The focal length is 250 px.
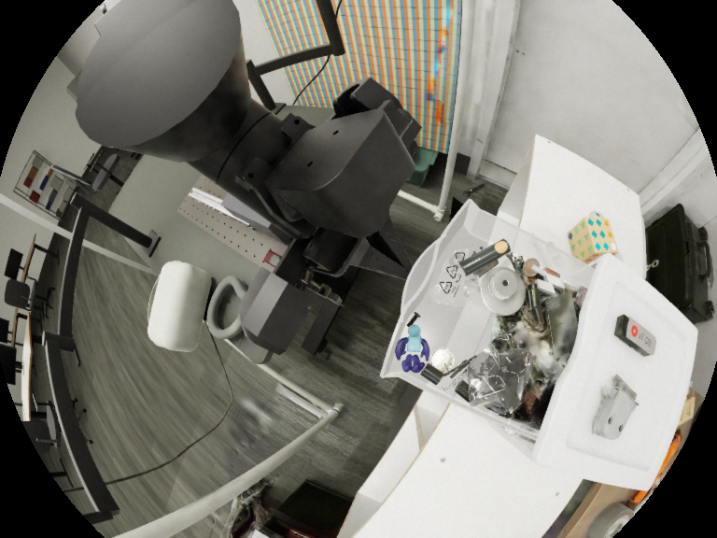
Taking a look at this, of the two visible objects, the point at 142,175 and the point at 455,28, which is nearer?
the point at 455,28

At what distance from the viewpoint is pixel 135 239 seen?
1.629 feet

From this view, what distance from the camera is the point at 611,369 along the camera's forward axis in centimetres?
11.6

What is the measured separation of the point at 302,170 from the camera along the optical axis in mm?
97

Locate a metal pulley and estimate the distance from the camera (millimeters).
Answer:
(504, 288), 194 millimeters

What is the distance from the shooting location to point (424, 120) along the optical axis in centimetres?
102.4

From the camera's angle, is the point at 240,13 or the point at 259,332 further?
the point at 240,13

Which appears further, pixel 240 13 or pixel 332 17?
pixel 240 13

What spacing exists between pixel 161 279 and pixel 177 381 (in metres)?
1.36

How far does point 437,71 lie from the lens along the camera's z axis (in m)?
0.76

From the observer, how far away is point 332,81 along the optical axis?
101.5cm

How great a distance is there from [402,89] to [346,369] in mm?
1294

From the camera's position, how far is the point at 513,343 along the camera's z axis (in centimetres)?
18.3

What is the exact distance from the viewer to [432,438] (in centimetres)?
27.2

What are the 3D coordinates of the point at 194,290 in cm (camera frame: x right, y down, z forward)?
(-30.8, 4.1, 41.0)

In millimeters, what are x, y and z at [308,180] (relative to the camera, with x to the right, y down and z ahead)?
(-18, -33, 89)

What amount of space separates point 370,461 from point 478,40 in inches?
71.21

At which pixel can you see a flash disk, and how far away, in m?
(633, 336), 0.109 m

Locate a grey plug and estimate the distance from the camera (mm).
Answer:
(613,398), 98 mm

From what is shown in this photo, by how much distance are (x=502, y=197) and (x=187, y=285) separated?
58.35 inches
